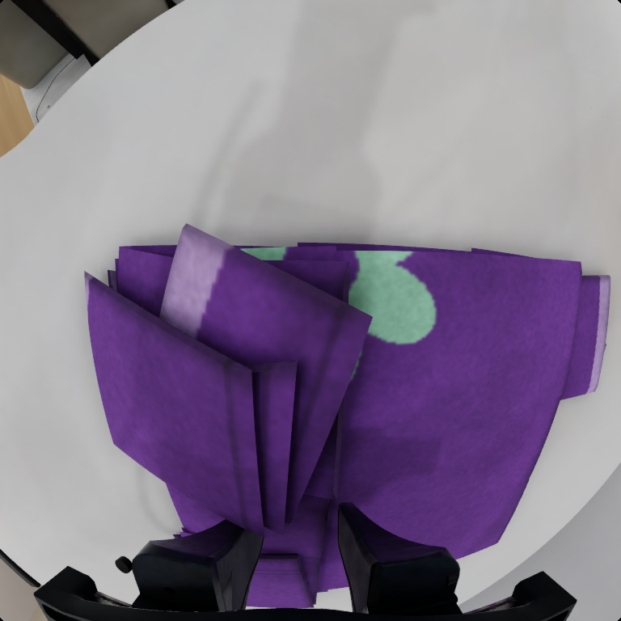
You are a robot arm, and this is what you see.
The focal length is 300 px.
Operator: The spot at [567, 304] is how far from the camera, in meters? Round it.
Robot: 0.12 m.
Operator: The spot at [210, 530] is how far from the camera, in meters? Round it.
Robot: 0.08 m.
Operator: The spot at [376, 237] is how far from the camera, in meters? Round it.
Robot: 0.12 m.
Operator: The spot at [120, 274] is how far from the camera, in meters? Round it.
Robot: 0.10 m.
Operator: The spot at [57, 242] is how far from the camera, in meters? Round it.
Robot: 0.11 m.
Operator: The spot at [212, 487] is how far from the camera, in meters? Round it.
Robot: 0.08 m.
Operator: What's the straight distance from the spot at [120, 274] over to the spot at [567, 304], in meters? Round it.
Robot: It's about 0.21 m.
